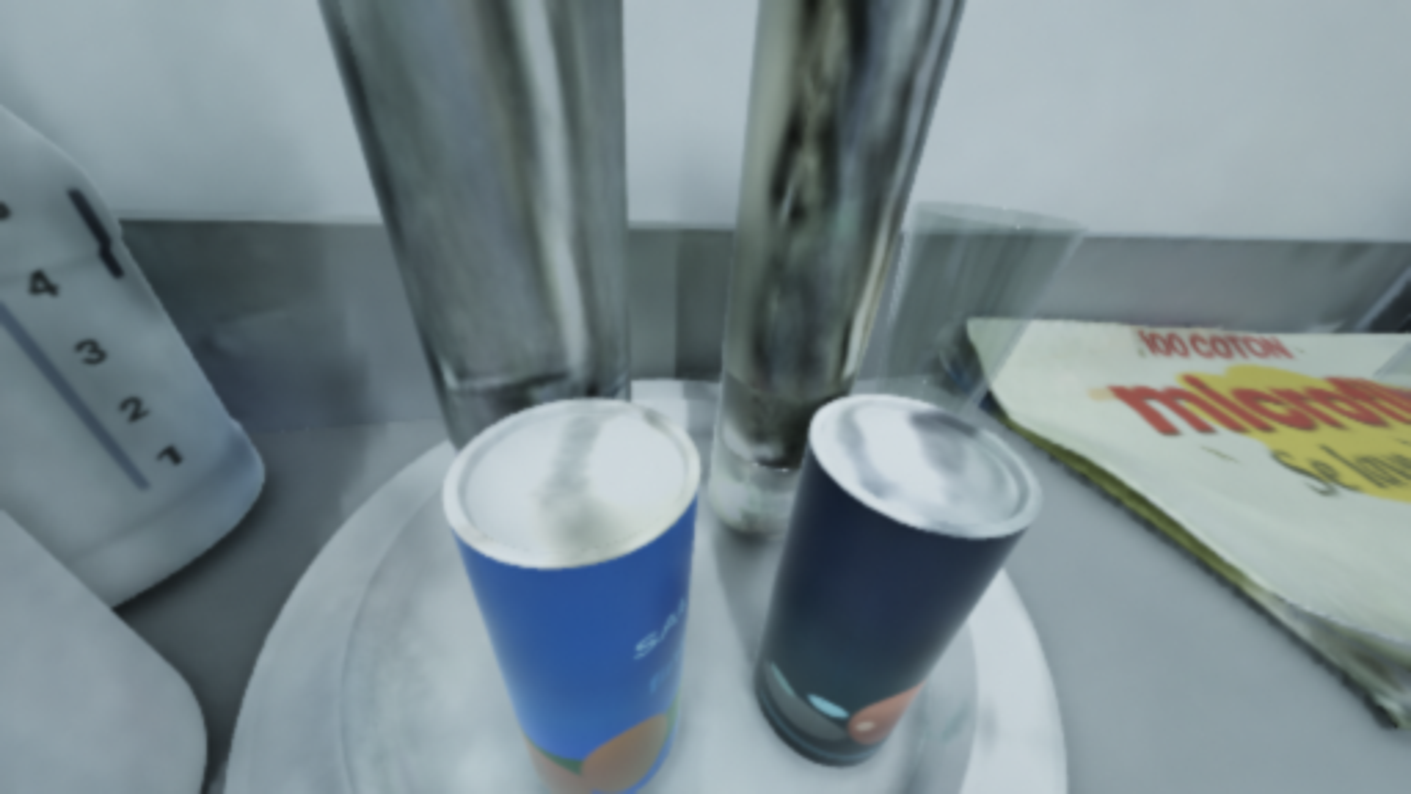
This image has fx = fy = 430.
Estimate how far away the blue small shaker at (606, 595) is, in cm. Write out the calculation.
Real span ≈ 3.6 cm
Endpoints: (474, 595), (688, 595)
Apparent span = 688 − 474 = 214 px
Depth = focal length × real span ÷ apparent span = 430 × 3.6 ÷ 214 = 7.2 cm
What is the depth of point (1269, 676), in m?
0.14
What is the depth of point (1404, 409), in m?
0.31
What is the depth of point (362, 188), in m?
0.19
